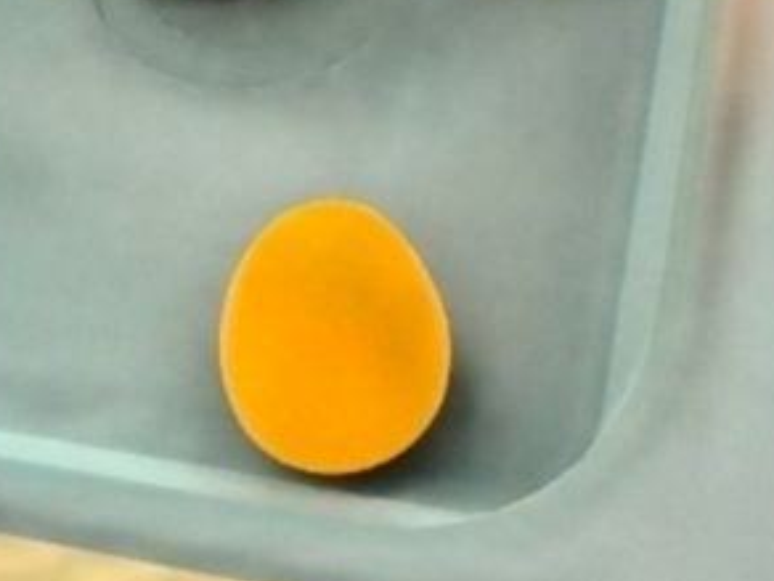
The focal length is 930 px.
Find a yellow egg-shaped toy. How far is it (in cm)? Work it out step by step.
Location: (340, 401)
Edge pixels: (220, 336), (447, 336)
Span in pixels = 447 - 220 = 227 px
Real span ~ 3.0 cm
Depth = focal length * real span / span in pixels = 930 * 3.0 / 227 = 12.3 cm
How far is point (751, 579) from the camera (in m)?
0.079
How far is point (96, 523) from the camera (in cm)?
8.2
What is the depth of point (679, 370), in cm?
8.6
